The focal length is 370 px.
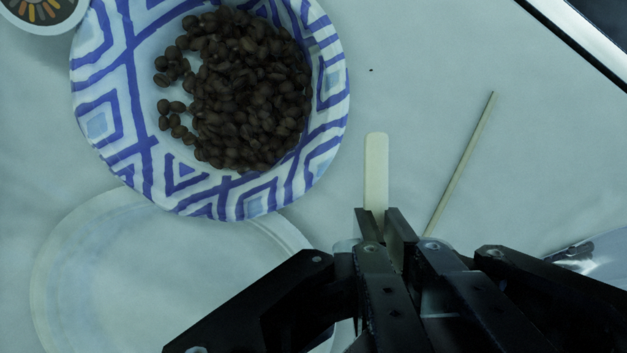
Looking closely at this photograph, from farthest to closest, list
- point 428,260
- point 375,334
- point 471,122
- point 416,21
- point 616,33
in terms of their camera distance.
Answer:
point 616,33 > point 471,122 > point 416,21 > point 428,260 > point 375,334

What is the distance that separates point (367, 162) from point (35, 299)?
0.263m

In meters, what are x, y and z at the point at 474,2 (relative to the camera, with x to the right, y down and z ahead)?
(0.100, -0.108, 0.229)

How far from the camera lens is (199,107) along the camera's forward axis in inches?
9.14

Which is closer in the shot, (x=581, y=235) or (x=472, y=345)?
(x=472, y=345)

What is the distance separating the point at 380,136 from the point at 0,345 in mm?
361

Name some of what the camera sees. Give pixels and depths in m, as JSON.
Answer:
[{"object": "spoon", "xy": [375, 163], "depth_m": 0.156}, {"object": "wooden stir stick", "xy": [487, 113], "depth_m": 0.248}]

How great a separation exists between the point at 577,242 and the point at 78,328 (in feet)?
1.297

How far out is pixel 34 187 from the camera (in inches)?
10.27

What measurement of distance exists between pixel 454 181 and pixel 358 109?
8.7cm

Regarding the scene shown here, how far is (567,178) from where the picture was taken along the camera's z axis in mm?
267

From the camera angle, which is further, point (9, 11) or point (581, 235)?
point (581, 235)

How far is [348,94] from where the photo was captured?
0.208m

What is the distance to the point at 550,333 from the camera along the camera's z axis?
0.105 meters

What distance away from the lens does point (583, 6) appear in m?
1.026

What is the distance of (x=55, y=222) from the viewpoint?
27.0 cm

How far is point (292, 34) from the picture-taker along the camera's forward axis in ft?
0.687

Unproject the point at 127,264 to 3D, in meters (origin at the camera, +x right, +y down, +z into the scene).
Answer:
(-0.142, 0.067, 0.280)
